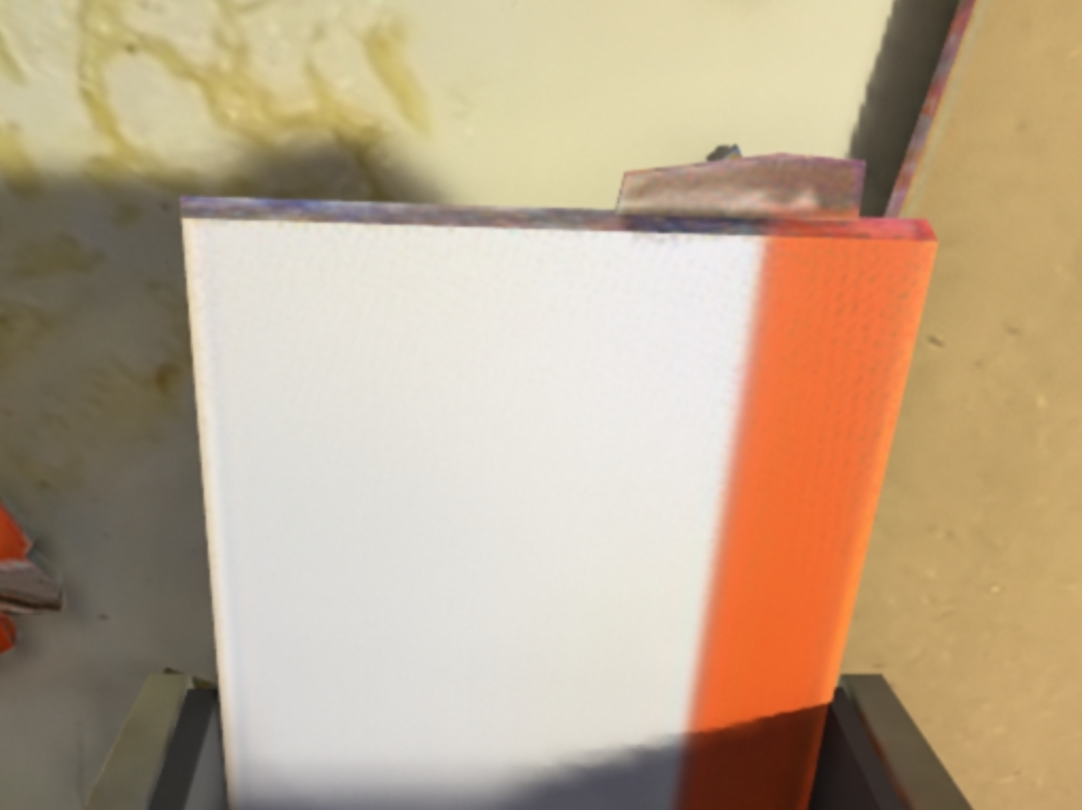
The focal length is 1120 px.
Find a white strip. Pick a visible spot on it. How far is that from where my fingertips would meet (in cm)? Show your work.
Where the fingertips would meet: pixel (512, 772), depth: about 11.5 cm
White strip: pixel (607, 461), depth: about 9.5 cm
Ahead = object depth - fingertip depth = 9.5 - 11.5 = -2.0 cm
Right of the fingertips: about 0.7 cm
Down from the fingertips: about -3.2 cm
Distance = sqrt(ahead^2 + right^2 + down^2) = sqrt((-2.0)^2 + 0.7^2 + (-3.2)^2) = 3.8 cm
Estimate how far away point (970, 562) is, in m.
0.151
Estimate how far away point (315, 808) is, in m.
0.113
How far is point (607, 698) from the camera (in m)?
0.107
